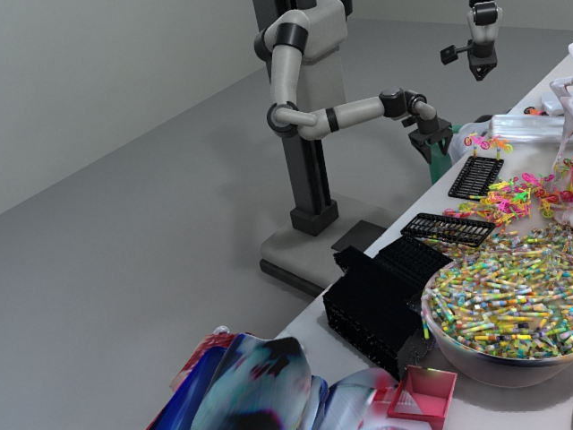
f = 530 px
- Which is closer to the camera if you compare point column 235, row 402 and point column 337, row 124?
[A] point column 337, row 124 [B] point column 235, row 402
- [B]
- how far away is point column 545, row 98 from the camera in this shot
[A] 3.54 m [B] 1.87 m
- [B]
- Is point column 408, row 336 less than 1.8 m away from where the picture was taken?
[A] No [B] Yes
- [B]
